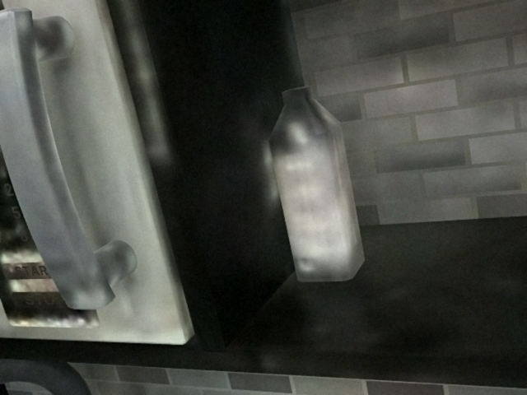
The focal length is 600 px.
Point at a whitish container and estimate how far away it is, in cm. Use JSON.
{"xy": [294, 134], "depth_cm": 23.5}
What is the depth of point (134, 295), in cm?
22.1
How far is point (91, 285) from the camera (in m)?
0.19
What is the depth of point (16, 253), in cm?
24.0
